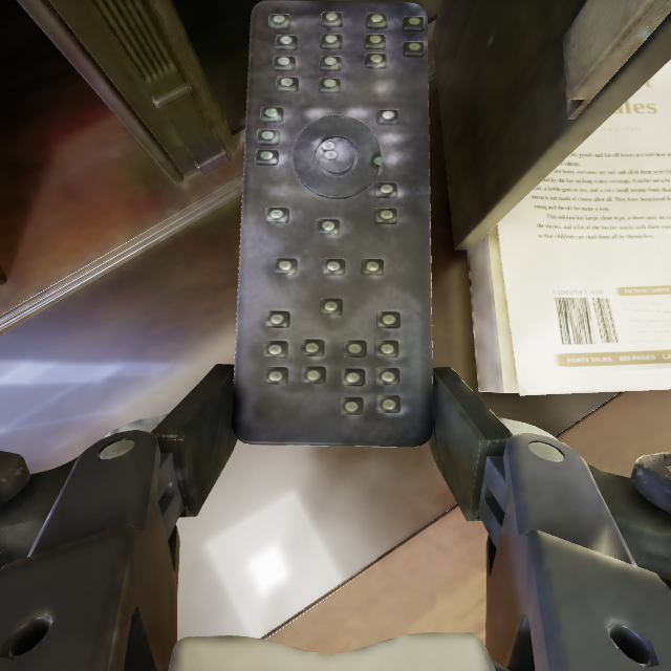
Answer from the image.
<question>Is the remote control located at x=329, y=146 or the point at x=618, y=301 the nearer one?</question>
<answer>The nearer one is the remote control located at x=329, y=146.</answer>
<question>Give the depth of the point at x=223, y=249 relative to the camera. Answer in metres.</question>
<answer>0.180 m.</answer>
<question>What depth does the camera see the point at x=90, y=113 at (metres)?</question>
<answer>Approximately 0.187 m.</answer>
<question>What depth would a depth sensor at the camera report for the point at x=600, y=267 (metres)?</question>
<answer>Approximately 0.150 m.</answer>
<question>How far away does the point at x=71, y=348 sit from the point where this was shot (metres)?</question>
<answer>Its depth is about 0.173 m.</answer>
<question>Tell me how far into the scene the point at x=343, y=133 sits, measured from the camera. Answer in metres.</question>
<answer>Looks like 0.090 m.</answer>
